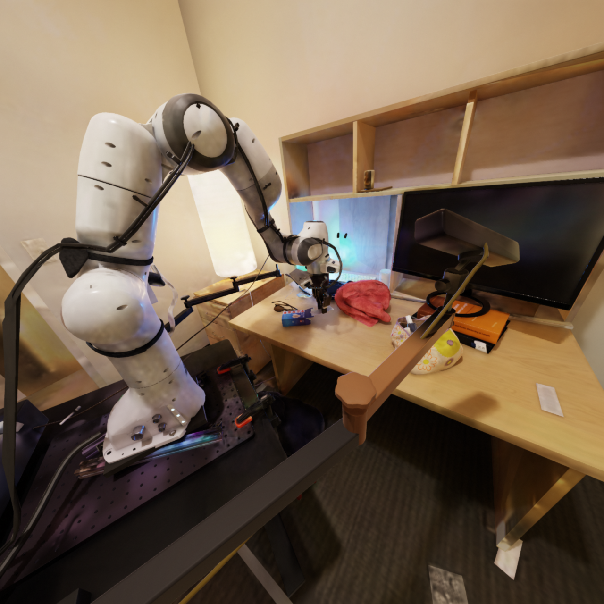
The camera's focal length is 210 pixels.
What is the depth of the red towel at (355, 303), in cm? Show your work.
Physical size ≈ 23.1 cm
Opposite edges: (335, 303), (389, 303)
Size in the image = 389 - 335 = 54 px
Distance = focal length · physical size / size in the image = 210 · 23.1 / 54 = 89.8 cm
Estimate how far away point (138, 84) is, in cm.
125.1
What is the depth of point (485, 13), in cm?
72.6
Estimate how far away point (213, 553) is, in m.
0.144
